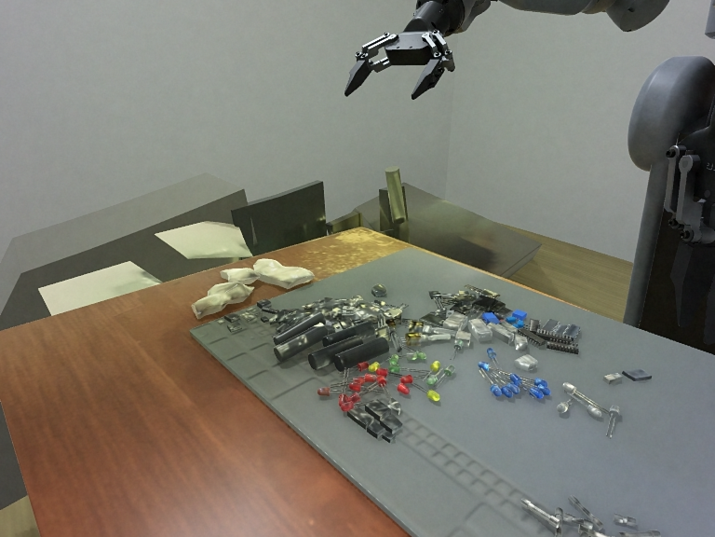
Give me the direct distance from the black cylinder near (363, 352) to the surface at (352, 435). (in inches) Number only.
3.0
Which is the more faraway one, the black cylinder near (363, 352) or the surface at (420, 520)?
black cylinder near (363, 352)
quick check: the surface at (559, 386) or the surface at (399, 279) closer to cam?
surface at (559, 386)
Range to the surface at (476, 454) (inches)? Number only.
10.7
